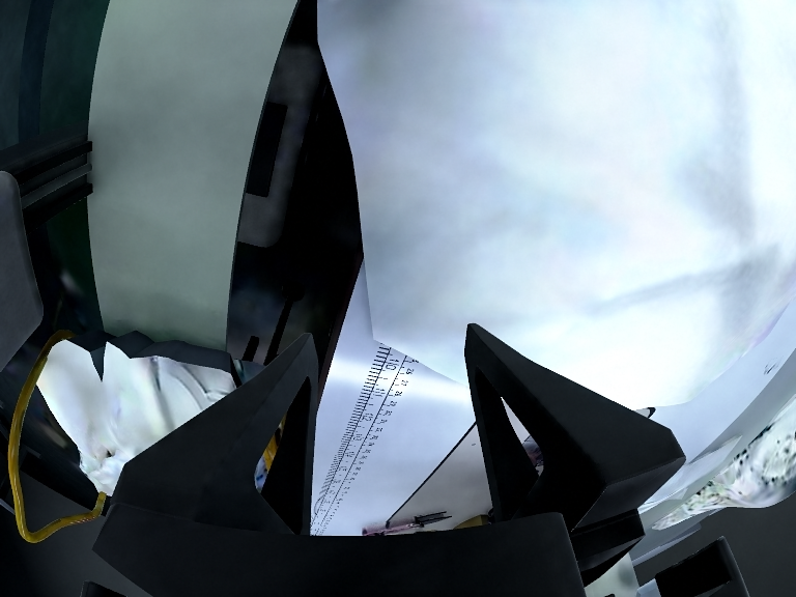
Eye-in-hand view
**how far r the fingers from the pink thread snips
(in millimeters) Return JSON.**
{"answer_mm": 316}

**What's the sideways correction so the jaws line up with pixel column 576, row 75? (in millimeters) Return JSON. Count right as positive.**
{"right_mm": 74}

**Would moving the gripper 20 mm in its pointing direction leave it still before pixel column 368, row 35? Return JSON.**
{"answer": true}

